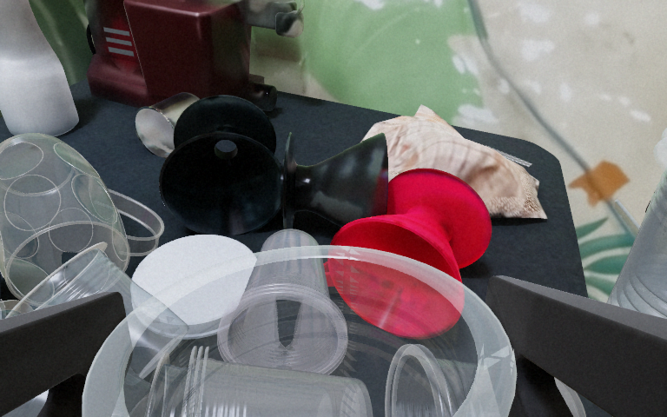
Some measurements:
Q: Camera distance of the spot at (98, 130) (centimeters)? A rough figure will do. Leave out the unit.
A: 48
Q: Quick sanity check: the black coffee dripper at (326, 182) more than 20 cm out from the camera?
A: Yes.
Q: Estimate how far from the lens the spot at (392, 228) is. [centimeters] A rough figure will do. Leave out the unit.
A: 31
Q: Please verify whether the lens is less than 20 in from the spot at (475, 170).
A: Yes.
